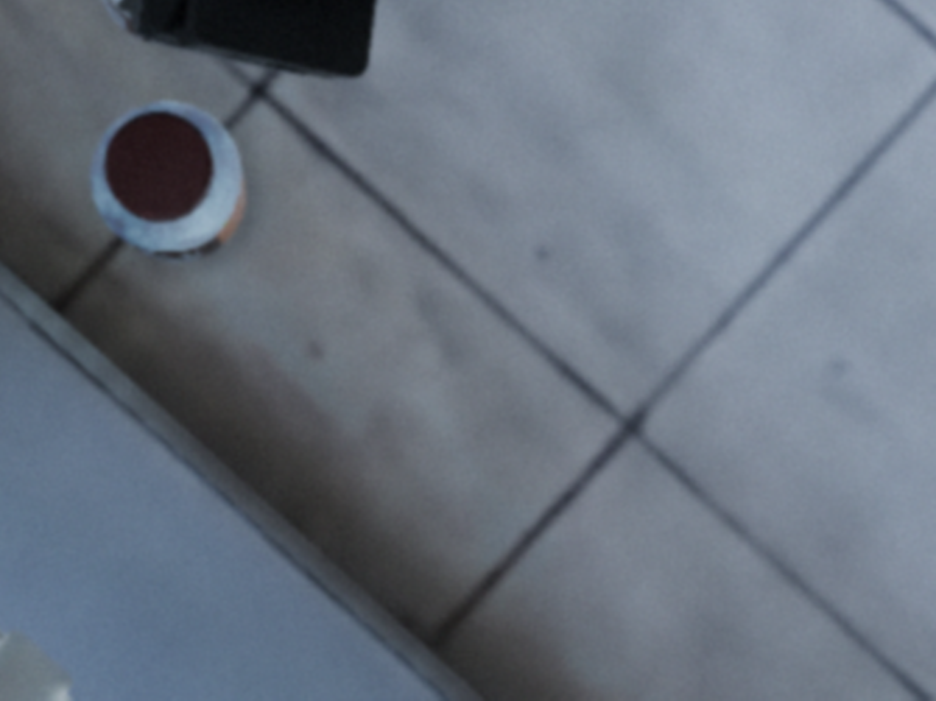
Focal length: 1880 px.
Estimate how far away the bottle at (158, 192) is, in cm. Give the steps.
Physical size ~ 5.3 cm
Opposite edges: (117, 234), (223, 128)
Apparent size = sqrt((223 - 117)**2 + (234 - 128)**2) = 150 px
Depth = focal length * physical size / apparent size = 1880 * 5.3 / 150 = 66.4 cm
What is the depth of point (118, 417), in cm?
61.0
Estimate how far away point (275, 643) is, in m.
0.60
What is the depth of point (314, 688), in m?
0.60
